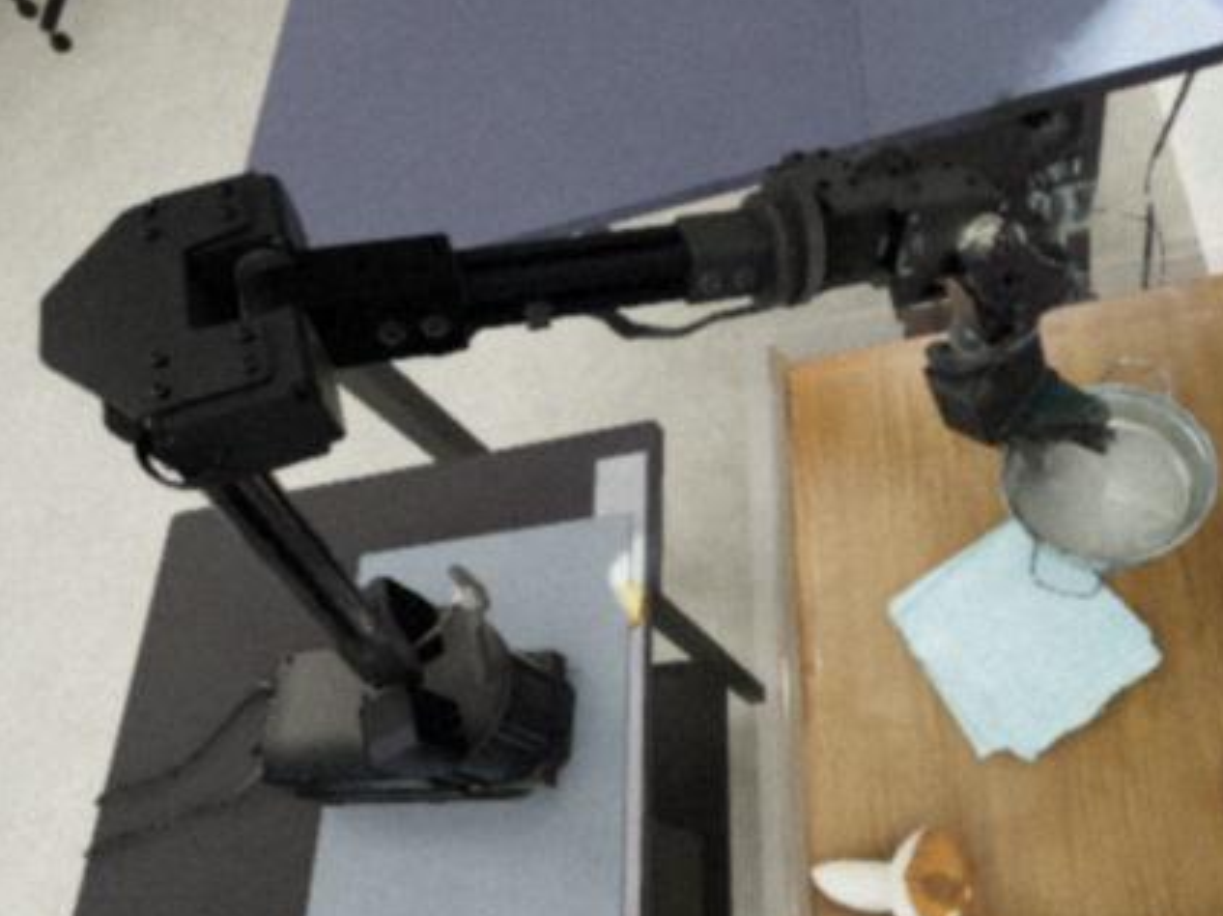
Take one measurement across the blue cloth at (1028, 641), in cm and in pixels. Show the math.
True span ≈ 12.1 cm
Edges: (966, 548), (1083, 724)
Apparent span = √((1083 - 966)² + (724 - 548)²) = 211 px
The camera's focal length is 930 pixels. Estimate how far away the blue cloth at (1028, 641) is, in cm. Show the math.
Depth = focal length · true span / apparent span = 930 · 12.1 / 211 = 53.3 cm
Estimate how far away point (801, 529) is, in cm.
61.9
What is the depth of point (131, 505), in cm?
192.9
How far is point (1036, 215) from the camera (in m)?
0.397
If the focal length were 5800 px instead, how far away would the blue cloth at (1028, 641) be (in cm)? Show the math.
Depth = focal length · true span / apparent span = 5800 · 12.1 / 211 = 332.6 cm
